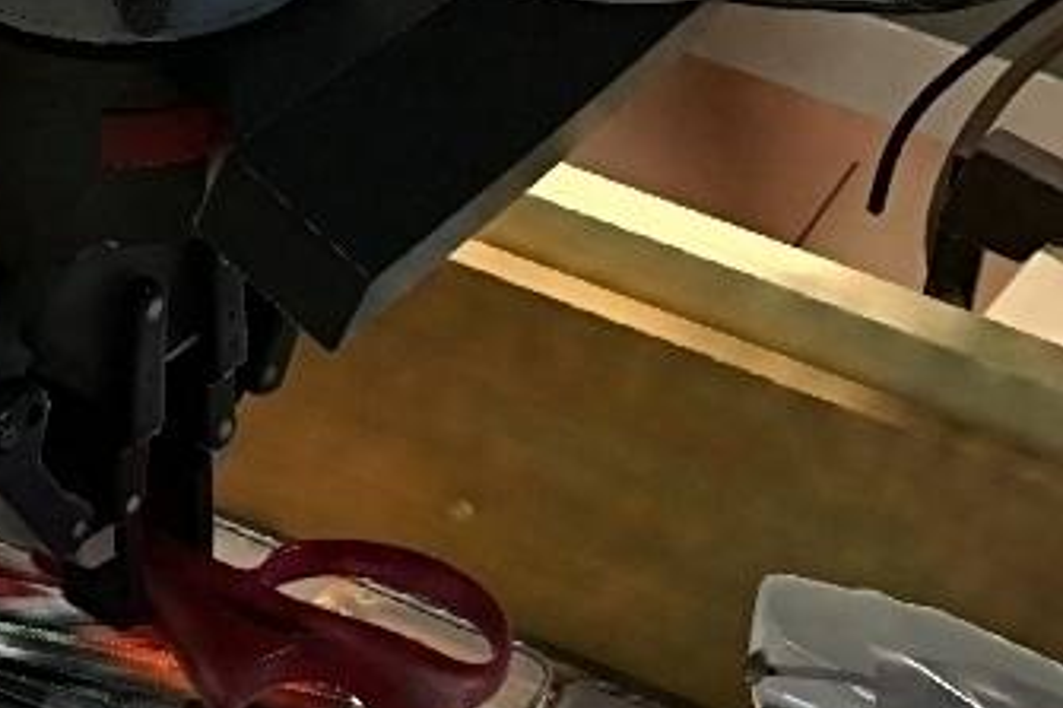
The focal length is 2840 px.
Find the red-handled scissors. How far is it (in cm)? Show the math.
Position in the image: (230, 639)
Opposite edges: (171, 654), (507, 678)
Size in the image = sqrt((507 - 171)^2 + (678 - 654)^2) = 337 px
Physical size ≈ 8.0 cm
Depth = focal length * physical size / size in the image = 2840 * 8.0 / 337 = 67.4 cm
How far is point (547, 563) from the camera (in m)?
0.894
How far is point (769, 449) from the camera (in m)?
0.826
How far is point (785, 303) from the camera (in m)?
0.808
